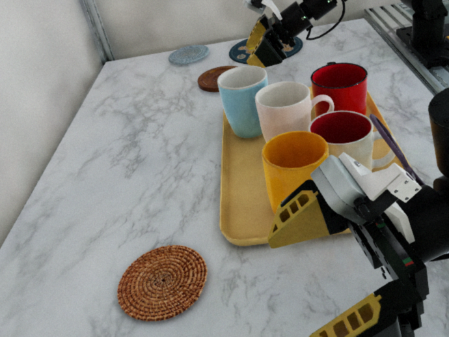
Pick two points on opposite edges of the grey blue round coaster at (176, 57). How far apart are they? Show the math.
Physical size ≈ 10.7 cm
Opposite edges: (168, 59), (209, 49)
Size in pixels = √((209 - 168)² + (59 - 49)²) = 42 px
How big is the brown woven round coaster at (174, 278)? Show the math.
Physical size ≈ 10.9 cm
Opposite edges: (120, 306), (204, 260)
Size in pixels = √((204 - 120)² + (306 - 260)²) = 96 px
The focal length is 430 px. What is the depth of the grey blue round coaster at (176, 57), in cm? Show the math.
Depth = focal length × physical size / size in pixels = 430 × 10.7 / 42 = 109.5 cm
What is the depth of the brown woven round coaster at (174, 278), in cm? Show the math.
Depth = focal length × physical size / size in pixels = 430 × 10.9 / 96 = 48.8 cm
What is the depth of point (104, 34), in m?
1.194
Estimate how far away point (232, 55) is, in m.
1.065
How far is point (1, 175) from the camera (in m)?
0.679
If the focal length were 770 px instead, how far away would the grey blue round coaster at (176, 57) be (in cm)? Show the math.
Depth = focal length × physical size / size in pixels = 770 × 10.7 / 42 = 196.2 cm
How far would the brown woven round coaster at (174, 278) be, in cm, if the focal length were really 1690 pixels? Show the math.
Depth = focal length × physical size / size in pixels = 1690 × 10.9 / 96 = 191.9 cm
